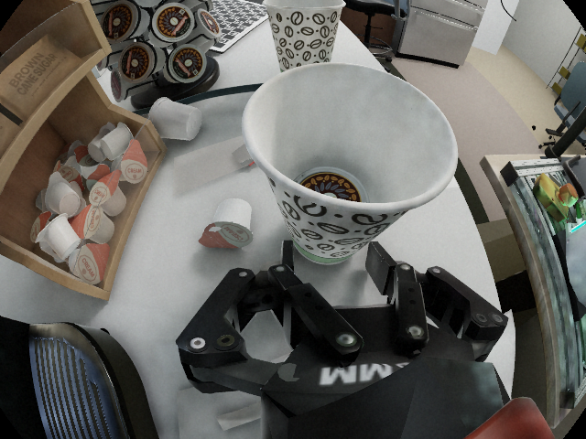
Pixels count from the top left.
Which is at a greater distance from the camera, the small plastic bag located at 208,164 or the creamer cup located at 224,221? I think the small plastic bag.
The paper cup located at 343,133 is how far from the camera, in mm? Roughly 141 mm.
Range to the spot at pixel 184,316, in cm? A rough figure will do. Estimated at 16 cm.
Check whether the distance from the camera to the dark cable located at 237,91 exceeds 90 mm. yes
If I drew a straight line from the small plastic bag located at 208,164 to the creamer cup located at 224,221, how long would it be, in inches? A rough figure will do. It's about 4 in.
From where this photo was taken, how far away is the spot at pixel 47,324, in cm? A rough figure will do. Its depth is about 11 cm.
